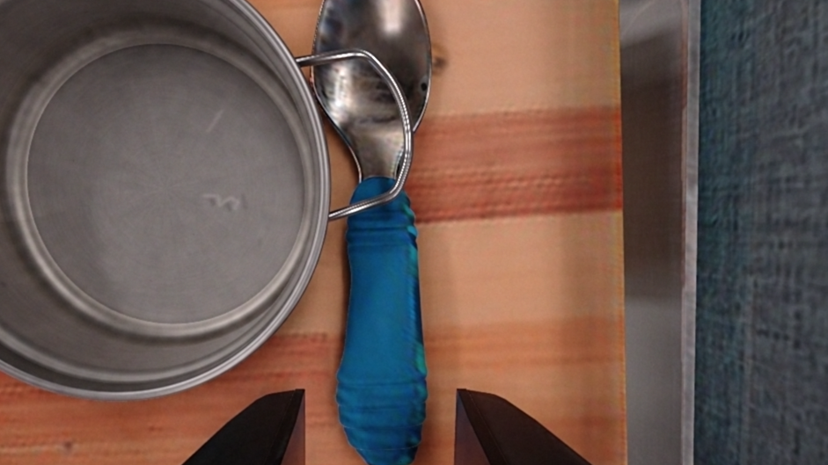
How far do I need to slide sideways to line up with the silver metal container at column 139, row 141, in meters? left: 0.067 m
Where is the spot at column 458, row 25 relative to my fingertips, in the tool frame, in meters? right: 0.022 m, up: 0.105 m, forward: 0.030 m
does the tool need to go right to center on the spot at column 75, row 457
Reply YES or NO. NO
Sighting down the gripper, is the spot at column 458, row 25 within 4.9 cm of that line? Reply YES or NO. NO
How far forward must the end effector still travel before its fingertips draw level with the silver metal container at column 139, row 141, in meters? about 0.028 m
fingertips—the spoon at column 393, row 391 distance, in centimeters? about 1.7 cm
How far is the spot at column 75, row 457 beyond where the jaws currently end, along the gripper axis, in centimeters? about 3.0 cm
